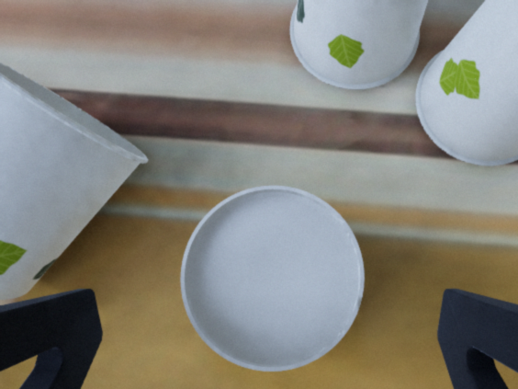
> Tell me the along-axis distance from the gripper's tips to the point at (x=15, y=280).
~6.1 cm
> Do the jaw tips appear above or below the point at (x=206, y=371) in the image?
Above
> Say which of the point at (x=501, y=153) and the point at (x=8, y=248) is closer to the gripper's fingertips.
The point at (x=8, y=248)
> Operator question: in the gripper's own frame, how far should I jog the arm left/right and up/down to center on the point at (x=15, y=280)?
11.2 cm left, 2.5 cm down
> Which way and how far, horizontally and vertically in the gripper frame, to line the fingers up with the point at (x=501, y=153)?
11.0 cm right, 2.1 cm up
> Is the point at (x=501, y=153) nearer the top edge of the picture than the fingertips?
Yes
